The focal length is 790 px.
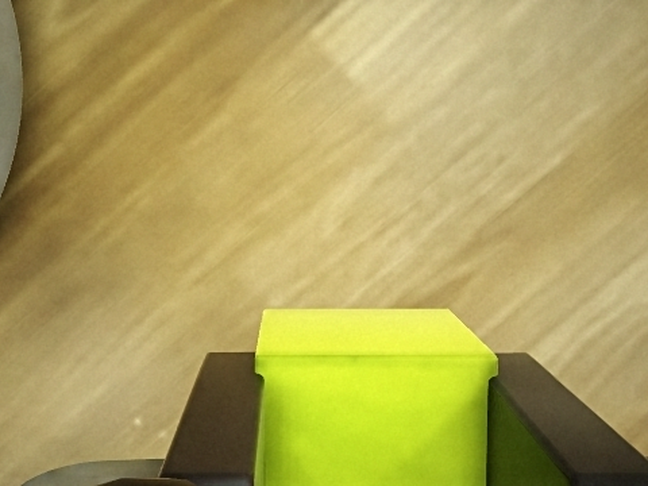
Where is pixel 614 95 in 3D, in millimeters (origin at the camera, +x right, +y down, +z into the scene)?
(60, -31, 166)

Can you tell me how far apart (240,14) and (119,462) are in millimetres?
116

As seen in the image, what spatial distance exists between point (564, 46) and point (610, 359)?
0.067 m

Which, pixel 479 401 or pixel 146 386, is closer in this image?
pixel 479 401

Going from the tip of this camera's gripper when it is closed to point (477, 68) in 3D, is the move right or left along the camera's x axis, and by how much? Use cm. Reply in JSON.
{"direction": "right", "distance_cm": 2.7}

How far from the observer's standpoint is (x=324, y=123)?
16.3 cm

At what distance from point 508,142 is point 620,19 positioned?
0.110ft

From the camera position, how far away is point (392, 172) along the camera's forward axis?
0.542ft

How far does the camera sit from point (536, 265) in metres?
0.168

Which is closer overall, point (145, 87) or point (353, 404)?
point (353, 404)

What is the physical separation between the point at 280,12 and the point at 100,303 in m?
0.071

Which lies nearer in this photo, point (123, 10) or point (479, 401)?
point (479, 401)

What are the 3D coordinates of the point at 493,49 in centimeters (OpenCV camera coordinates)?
(3.5, -4.0, 16.4)

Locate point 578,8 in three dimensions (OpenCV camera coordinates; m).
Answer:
(0.052, -0.048, 0.164)

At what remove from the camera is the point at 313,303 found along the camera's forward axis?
0.167m

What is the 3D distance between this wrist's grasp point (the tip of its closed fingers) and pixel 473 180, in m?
0.085

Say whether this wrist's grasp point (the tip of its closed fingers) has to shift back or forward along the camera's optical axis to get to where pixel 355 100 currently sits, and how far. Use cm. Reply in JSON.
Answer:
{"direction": "forward", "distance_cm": 6.9}

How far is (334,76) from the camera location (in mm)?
163

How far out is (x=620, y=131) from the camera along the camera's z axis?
0.547 feet

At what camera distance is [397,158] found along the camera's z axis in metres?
0.165

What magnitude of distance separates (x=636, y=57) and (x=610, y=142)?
1.8 centimetres

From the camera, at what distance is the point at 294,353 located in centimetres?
8.3

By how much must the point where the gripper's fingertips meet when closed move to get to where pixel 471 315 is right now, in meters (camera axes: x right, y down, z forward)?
(0.026, -0.009, 0.075)

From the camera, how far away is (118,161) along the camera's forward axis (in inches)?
6.38
